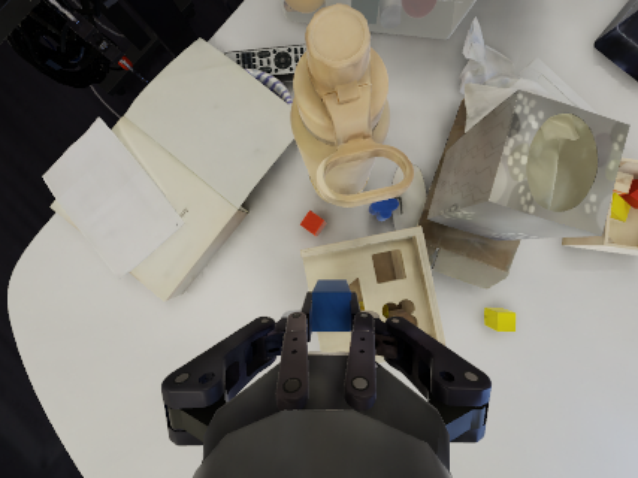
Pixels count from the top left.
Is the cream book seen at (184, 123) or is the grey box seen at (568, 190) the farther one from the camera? cream book
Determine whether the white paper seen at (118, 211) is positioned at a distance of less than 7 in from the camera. Nope.
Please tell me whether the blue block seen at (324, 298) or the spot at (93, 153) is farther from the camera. spot at (93, 153)
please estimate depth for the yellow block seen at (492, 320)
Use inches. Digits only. 13.4
